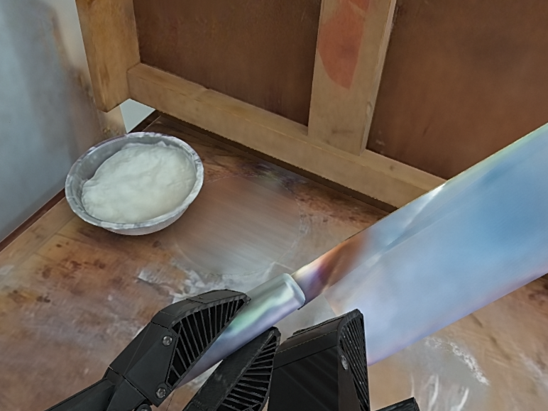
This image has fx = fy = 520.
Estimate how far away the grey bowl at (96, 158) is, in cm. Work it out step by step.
Physical span: about 15.0 cm
Edge pixels: (65, 183), (202, 183)
Span in pixels = 202 - 65 = 137 px
Depth = focal length * physical span / span in pixels = 520 * 15.0 / 137 = 56.9 cm
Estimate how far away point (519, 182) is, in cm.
28.9
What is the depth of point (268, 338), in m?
0.286
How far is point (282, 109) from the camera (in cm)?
60.3
